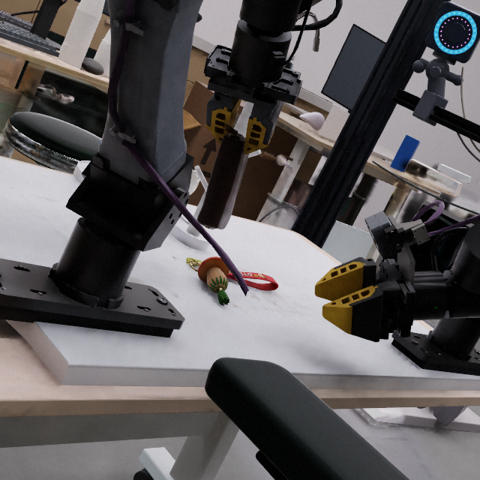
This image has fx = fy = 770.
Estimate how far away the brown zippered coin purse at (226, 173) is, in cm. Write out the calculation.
Physical size ≈ 10.8 cm
Opposite edges: (210, 229), (239, 133)
Apparent size = √((239 − 210)² + (229 − 133)²) = 100 px
Depth = focal length × physical size / apparent size = 770 × 10.8 / 100 = 83.2 cm
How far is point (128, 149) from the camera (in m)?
0.61
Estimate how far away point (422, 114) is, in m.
2.10
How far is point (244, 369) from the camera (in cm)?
59.2
